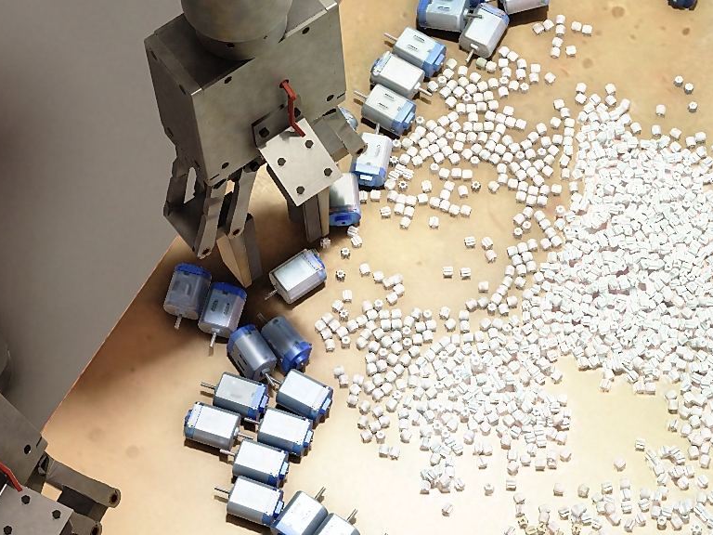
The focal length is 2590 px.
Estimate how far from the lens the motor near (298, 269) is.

Approx. 4.4 feet

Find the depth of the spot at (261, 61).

Approx. 3.8 feet

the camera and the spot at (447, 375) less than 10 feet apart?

Yep

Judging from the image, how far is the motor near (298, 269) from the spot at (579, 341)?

Approx. 0.5 feet

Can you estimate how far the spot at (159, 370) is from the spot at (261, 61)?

Approx. 0.8 feet

